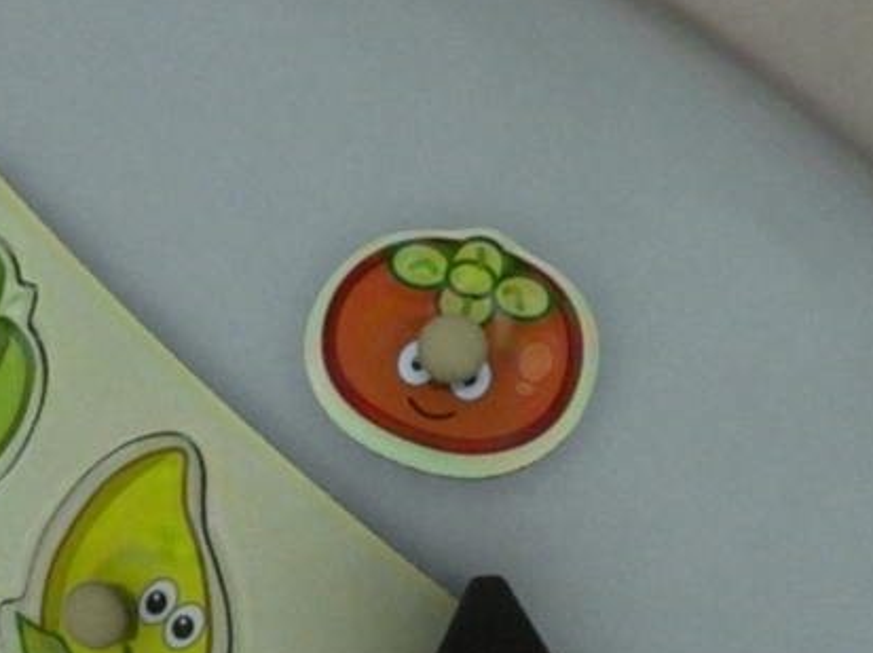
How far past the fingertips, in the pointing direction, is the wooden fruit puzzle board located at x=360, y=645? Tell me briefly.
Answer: Around 7mm forward.
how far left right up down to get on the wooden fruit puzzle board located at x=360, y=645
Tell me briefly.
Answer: 21mm to the left and 17mm down should do it.
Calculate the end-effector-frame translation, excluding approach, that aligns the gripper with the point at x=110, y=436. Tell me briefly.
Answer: You'd go 69mm to the left and 8mm up.
